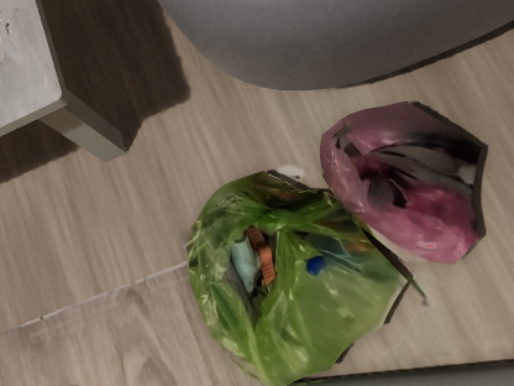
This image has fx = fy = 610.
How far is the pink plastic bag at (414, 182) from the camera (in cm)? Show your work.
True size ~ 20.1 cm
Endpoints: (336, 122), (478, 231)
Size in pixels = sqrt((478 - 336)**2 + (231 - 122)**2) = 179 px
Distance from the camera = focal length * true size / size in pixels = 610 * 20.1 / 179 = 68.5 cm
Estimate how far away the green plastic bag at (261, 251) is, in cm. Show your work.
True size ~ 24.5 cm
Endpoints: (212, 194), (343, 349)
Size in pixels = sqrt((343 - 212)**2 + (349 - 194)**2) = 203 px
Distance from the camera = focal length * true size / size in pixels = 610 * 24.5 / 203 = 73.6 cm
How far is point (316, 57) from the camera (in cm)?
64.7
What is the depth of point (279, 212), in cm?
73.1
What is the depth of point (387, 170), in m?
0.69
